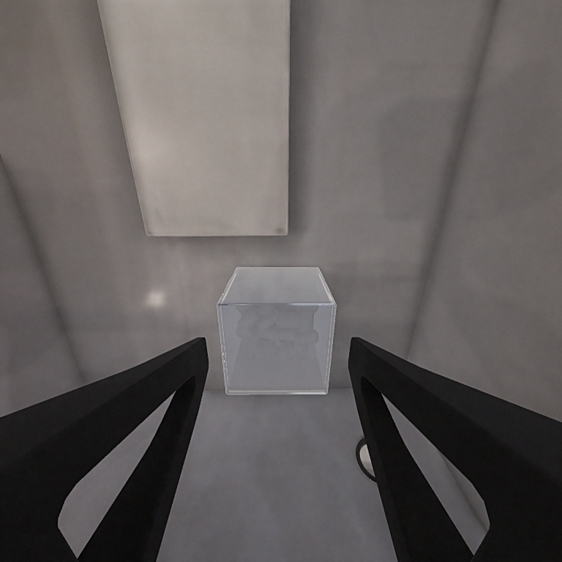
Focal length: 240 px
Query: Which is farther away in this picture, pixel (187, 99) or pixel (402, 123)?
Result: Pixel (402, 123)
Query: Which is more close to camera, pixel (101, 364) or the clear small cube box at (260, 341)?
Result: The clear small cube box at (260, 341)
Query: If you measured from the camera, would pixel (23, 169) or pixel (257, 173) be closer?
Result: Pixel (257, 173)
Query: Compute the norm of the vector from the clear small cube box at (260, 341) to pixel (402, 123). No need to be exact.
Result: About 11 cm
